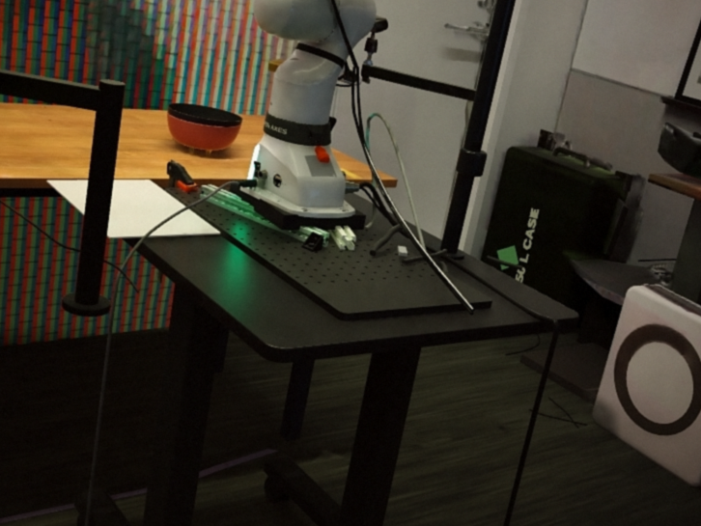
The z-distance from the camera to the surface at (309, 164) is 1.81 meters.
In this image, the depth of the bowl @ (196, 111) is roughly 2.42 meters.
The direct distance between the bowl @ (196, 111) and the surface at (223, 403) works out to 0.83 meters.
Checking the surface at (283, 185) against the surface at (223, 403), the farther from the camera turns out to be the surface at (223, 403).
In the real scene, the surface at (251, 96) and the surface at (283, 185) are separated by 1.37 meters, point to point.
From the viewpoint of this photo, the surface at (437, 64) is 3.84 meters away.
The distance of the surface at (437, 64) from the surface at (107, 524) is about 2.34 meters.
